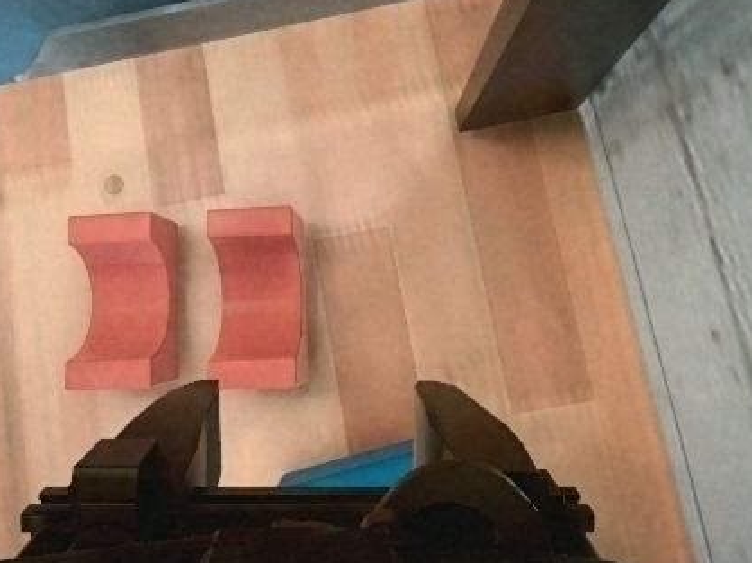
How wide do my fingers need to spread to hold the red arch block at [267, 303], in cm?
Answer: 3.0 cm, roughly.
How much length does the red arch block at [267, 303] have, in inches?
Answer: I'd put the red arch block at [267, 303] at 2.3 in.
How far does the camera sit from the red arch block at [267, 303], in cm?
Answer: It's about 22.3 cm away.
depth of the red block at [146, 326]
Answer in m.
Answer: Approximately 0.224 m.
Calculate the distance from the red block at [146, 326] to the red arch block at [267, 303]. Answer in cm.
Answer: My estimate is 4.4 cm.
